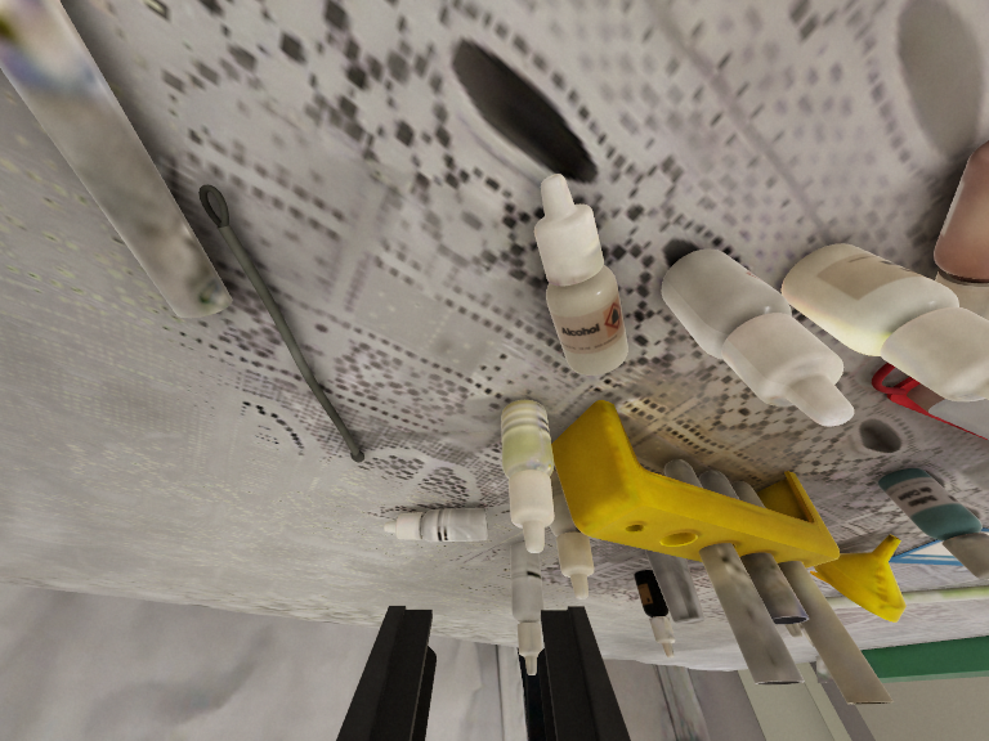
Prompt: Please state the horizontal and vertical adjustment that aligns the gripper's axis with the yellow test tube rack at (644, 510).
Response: Right: 6.5 centimeters, up: 0.3 centimeters

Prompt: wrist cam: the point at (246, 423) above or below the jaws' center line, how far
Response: Up: 1.7 centimeters

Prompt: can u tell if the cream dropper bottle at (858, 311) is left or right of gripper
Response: Right

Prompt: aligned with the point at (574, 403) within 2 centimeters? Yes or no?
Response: No

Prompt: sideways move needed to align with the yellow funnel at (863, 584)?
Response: Right: 30.2 centimeters

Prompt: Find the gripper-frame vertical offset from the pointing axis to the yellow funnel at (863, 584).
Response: Down: 14.7 centimeters

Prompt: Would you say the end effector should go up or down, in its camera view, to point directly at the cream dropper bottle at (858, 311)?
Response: Up

